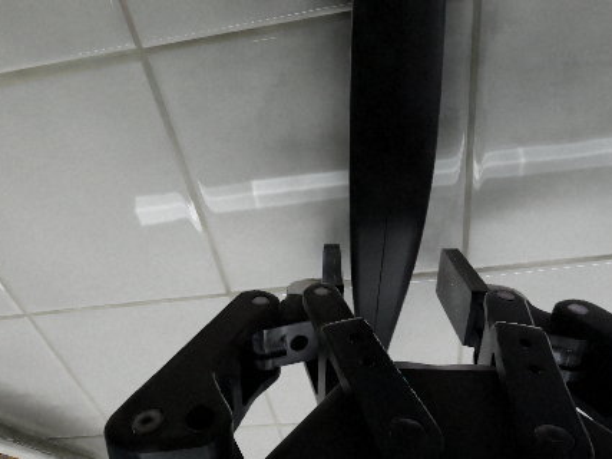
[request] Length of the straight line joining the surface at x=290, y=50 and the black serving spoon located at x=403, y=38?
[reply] 4.1 cm
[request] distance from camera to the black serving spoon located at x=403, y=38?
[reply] 11.1 cm
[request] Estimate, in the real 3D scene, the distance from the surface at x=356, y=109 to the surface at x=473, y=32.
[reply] 5.0 cm
